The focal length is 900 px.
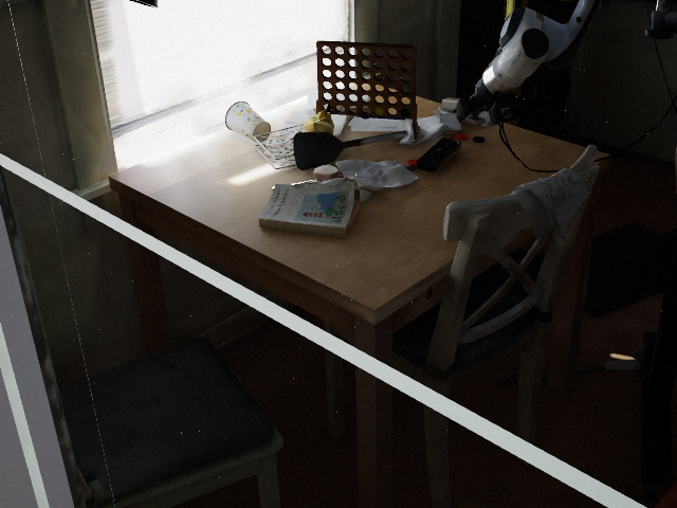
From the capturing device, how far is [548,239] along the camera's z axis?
335.9 cm

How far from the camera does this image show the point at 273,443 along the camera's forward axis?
182.8 centimetres

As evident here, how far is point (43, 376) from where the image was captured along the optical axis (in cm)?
110.2

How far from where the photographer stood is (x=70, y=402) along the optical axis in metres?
1.892

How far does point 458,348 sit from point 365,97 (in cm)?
85.3

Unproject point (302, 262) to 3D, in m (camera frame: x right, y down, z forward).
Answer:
(-0.076, 0.019, 1.859)

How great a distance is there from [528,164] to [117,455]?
1.189 m

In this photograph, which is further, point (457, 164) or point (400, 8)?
point (400, 8)

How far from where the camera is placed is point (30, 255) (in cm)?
221.2

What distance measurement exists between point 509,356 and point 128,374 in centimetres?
88.6

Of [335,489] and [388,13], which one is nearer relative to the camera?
[335,489]

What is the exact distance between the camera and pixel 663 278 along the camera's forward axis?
3.105 meters

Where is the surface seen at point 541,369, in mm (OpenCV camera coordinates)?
(505, 289, 2237)

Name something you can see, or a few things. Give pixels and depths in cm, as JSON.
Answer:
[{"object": "paperback book", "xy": [295, 206], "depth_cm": 200.9}, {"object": "white towel", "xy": [562, 192], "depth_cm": 178.1}, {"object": "patterned napkin holder", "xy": [273, 151], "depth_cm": 224.9}, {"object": "brown game rack", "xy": [413, 60], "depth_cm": 227.6}, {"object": "black spatula", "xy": [322, 152], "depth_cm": 223.0}]

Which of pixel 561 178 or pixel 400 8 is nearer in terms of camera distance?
pixel 561 178

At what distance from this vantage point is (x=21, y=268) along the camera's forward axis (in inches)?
40.36

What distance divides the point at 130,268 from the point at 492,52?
68.04 inches

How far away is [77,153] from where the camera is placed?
2.190 metres
